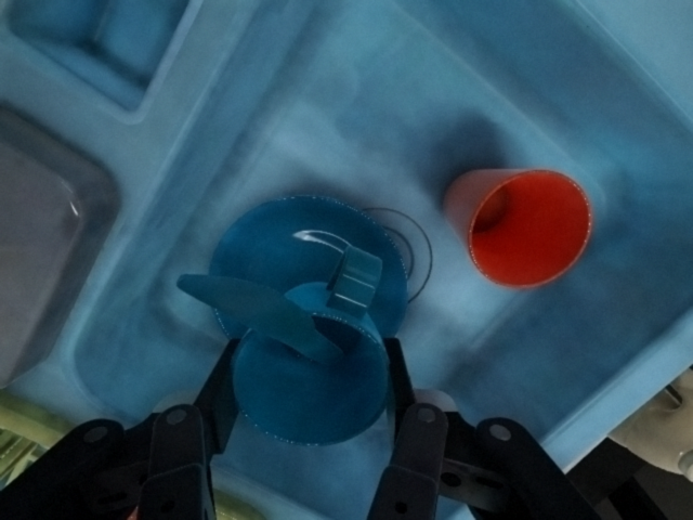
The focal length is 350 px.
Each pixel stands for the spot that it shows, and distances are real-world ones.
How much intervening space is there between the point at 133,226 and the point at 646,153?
0.180 meters

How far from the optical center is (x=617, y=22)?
93mm

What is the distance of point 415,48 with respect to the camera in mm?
146

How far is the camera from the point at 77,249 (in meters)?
0.101

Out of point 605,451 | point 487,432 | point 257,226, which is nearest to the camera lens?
point 487,432

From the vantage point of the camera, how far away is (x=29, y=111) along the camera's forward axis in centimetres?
10.0

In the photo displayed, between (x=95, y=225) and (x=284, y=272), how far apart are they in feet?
0.284

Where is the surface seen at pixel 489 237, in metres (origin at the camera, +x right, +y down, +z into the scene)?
(0.066, -0.010, 0.163)

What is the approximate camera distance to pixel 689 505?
1227 millimetres

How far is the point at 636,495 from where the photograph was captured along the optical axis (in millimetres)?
889

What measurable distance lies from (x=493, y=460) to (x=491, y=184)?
81 mm

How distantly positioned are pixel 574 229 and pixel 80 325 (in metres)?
0.177

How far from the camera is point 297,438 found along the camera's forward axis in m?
0.135

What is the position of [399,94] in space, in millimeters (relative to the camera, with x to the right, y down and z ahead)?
(23, -71, 152)

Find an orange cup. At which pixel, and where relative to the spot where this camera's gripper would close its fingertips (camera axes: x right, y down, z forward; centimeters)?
(501, 242), offset (8.1, -4.7, 0.9)

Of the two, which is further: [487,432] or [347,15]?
[347,15]

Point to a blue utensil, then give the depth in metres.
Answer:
[277,317], 0.108 metres

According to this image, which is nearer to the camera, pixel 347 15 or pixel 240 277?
pixel 347 15

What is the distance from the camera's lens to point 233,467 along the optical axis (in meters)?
0.150
